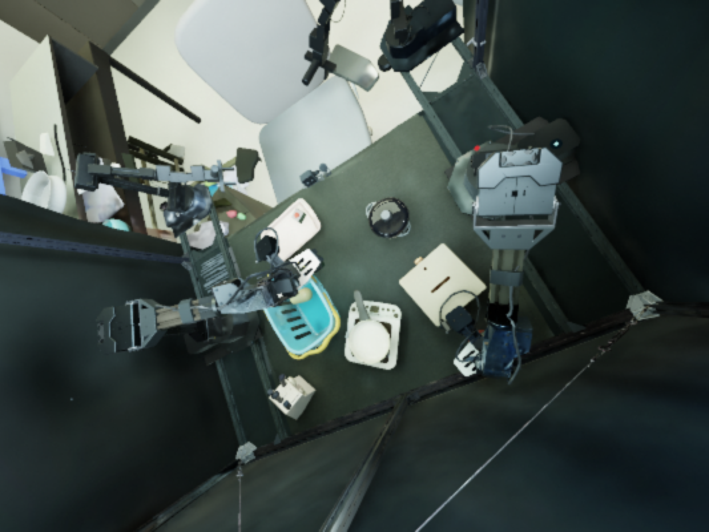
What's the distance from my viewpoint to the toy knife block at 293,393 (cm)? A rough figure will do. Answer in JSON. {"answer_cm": 79}
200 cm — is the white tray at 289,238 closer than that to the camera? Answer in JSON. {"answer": true}
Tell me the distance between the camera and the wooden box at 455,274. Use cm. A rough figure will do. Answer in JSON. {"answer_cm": 67}
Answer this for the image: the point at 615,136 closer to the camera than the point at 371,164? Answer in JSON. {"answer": true}
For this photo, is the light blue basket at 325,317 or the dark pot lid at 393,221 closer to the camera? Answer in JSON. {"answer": "dark pot lid"}
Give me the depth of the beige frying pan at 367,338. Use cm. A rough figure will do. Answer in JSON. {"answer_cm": 80}
